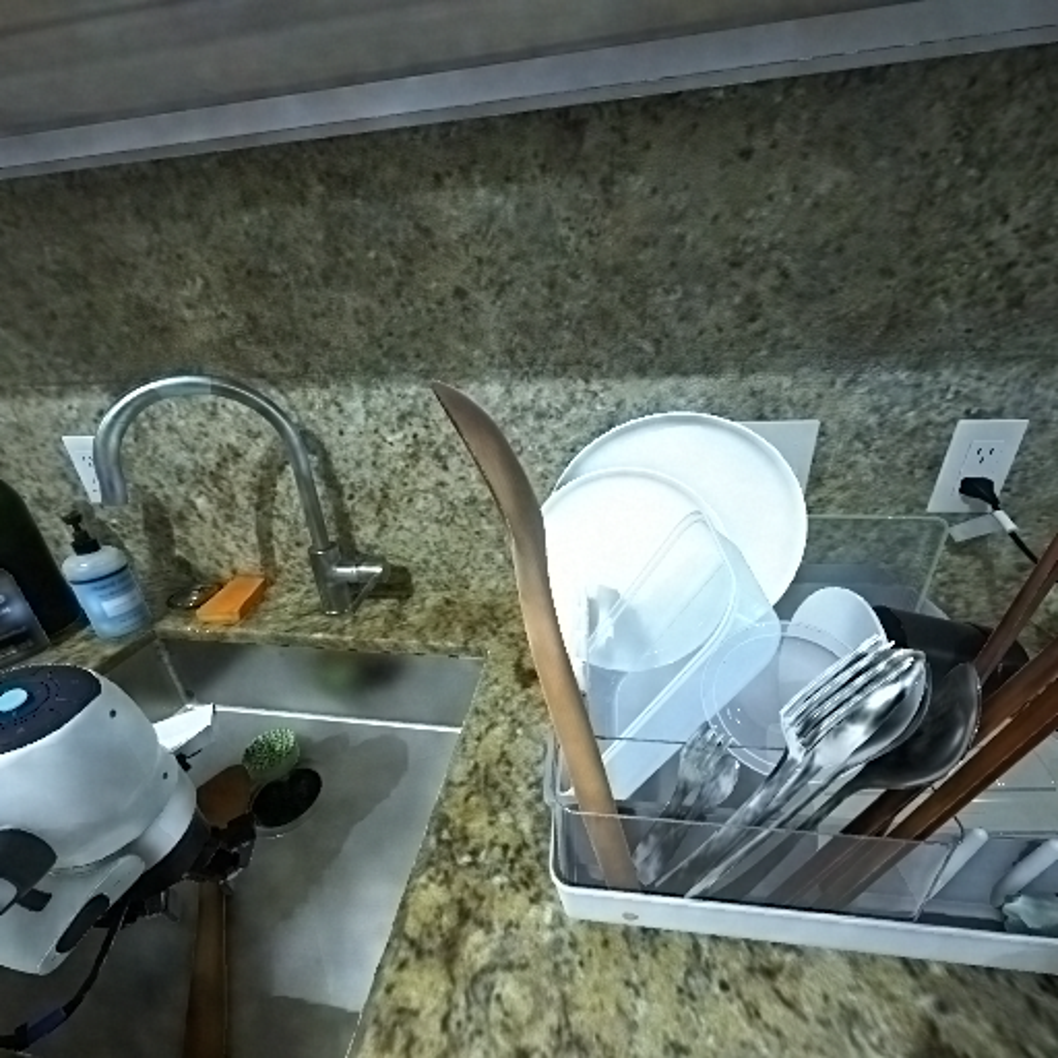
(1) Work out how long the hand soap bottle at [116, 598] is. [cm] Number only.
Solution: 12.7
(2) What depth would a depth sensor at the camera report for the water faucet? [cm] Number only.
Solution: 53.4
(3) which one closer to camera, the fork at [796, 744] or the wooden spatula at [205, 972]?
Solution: fork
